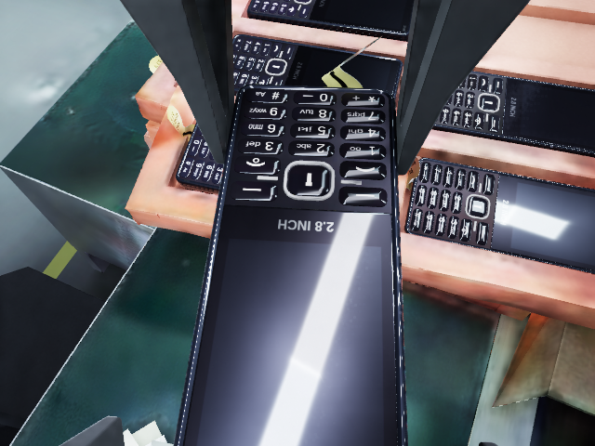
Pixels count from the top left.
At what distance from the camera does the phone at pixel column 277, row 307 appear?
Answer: Maybe 129 millimetres.
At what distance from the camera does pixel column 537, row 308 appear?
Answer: Maybe 285 millimetres.
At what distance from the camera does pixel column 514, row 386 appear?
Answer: Maybe 346 millimetres.
